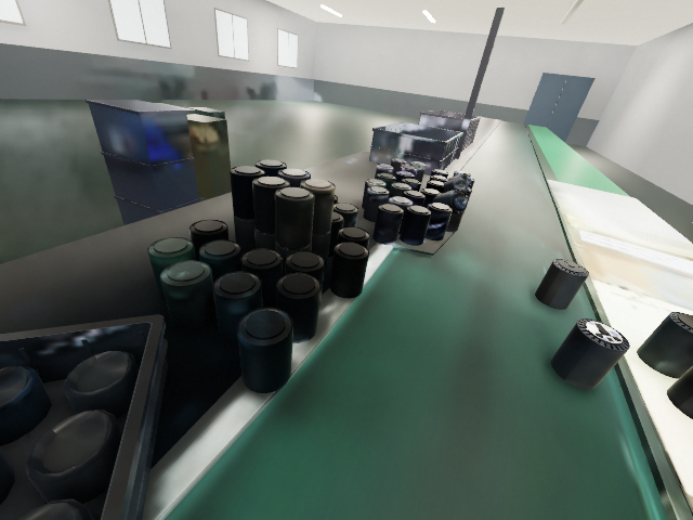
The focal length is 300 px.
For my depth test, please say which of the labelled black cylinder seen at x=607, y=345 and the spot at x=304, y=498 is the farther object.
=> the labelled black cylinder seen at x=607, y=345
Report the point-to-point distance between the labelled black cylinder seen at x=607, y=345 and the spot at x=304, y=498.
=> 16.2 inches
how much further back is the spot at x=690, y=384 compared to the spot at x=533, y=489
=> 3.2 inches
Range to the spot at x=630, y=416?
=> 15.6 inches
